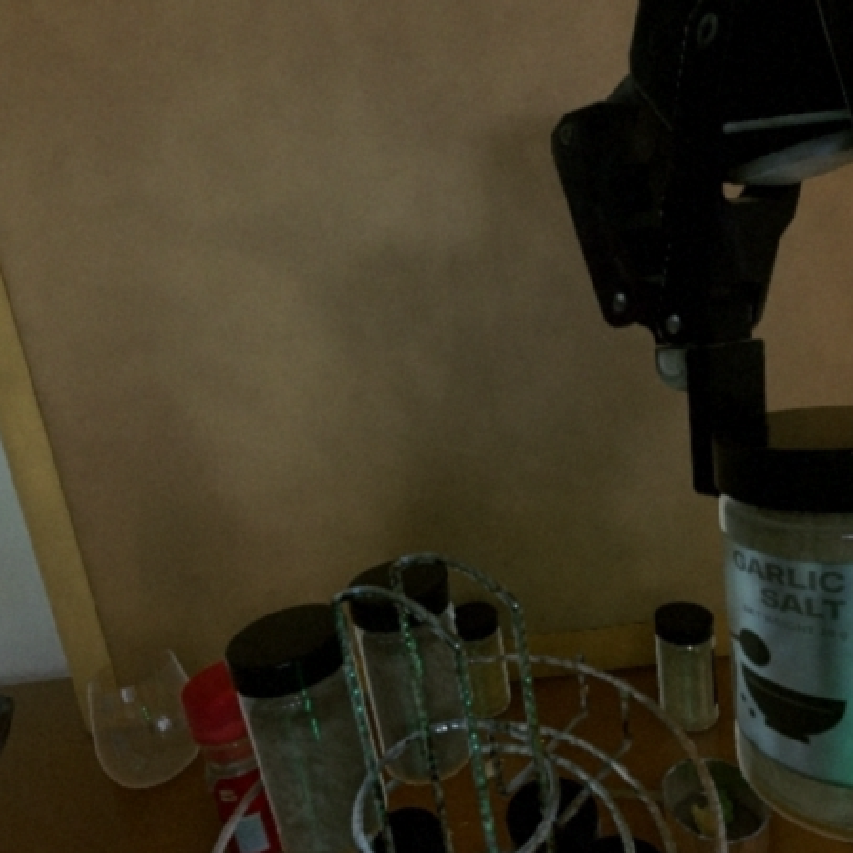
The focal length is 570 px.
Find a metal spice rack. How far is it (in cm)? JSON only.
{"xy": [464, 686], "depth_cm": 16.1}
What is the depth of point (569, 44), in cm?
44.2
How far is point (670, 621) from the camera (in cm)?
44.3
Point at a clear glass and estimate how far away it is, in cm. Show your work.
Position in the image: (136, 728)
Edge pixels: (132, 652), (151, 785)
Span in pixels = sqrt((151 - 132)^2 + (785 - 652)^2) = 134 px
Physical span: about 11.0 cm
Depth = focal length * physical span / span in pixels = 570 * 11.0 / 134 = 46.8 cm
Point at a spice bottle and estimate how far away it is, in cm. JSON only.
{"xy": [850, 756], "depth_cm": 11.9}
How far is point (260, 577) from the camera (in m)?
0.527
